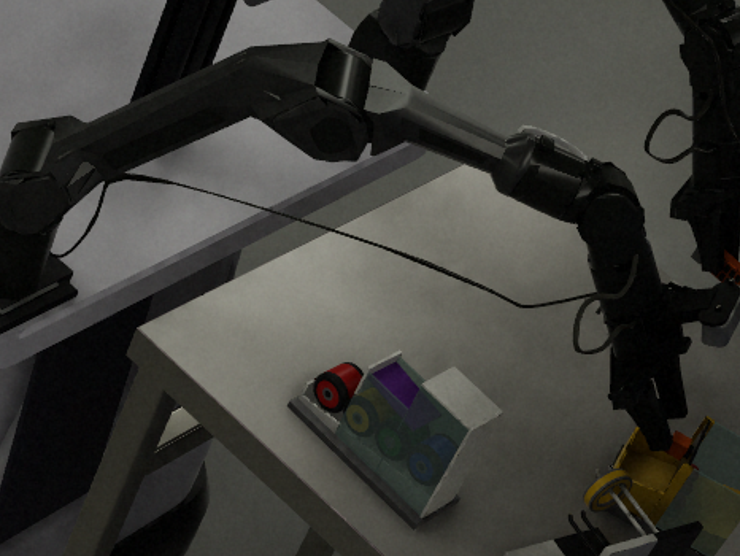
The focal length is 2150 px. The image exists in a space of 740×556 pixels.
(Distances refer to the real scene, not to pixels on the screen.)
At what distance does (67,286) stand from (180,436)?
0.187 m

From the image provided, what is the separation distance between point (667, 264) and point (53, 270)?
192.1cm

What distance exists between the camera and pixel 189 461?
260.2cm

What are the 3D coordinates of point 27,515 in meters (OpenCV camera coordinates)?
(-0.374, 0.259, 2.346)

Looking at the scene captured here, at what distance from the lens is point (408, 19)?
2305mm

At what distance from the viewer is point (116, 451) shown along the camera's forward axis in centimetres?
202.7

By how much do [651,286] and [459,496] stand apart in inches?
10.13

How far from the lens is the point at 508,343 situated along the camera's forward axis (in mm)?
2121

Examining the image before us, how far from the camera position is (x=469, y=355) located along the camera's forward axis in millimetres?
2087

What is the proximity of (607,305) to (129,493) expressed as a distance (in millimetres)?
506

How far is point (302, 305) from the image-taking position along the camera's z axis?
2.051m

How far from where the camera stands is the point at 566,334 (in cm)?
216.5

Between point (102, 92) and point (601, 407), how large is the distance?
618mm

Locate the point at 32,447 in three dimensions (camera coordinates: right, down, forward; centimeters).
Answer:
(-35.4, 17.7, 225.5)

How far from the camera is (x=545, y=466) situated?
200.8cm

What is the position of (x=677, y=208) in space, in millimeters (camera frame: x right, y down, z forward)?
(301, -68, 2110)

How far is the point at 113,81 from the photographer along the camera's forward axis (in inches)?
89.76
